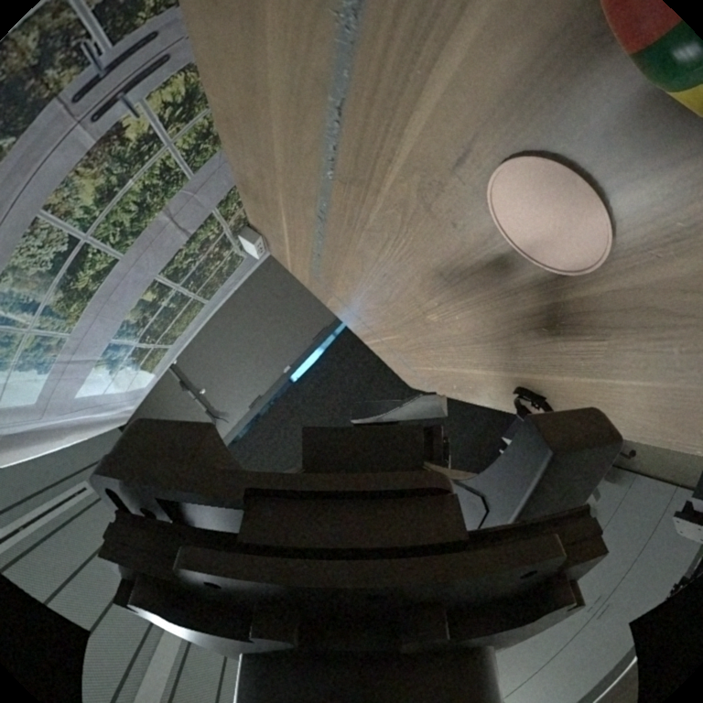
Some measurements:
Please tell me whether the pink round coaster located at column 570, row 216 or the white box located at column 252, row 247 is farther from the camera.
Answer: white box
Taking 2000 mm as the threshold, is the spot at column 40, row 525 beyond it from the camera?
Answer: no
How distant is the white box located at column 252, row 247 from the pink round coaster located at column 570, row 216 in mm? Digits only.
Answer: 892
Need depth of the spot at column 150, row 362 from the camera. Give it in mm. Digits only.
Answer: 919
